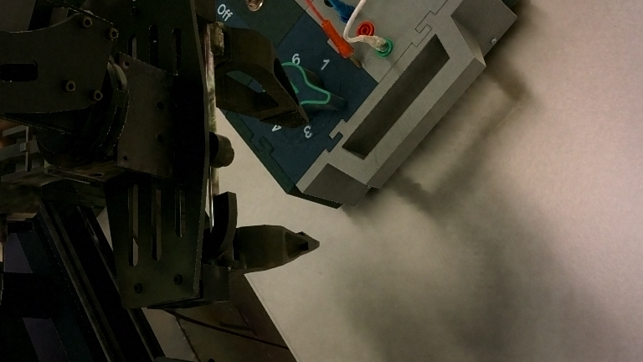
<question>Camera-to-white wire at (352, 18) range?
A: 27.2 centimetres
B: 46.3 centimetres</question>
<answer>B</answer>
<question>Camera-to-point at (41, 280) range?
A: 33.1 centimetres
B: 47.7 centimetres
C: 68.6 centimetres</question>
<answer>C</answer>
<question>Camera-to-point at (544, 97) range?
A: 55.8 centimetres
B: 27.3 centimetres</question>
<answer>A</answer>
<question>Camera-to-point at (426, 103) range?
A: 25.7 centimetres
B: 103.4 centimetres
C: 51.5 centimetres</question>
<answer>C</answer>
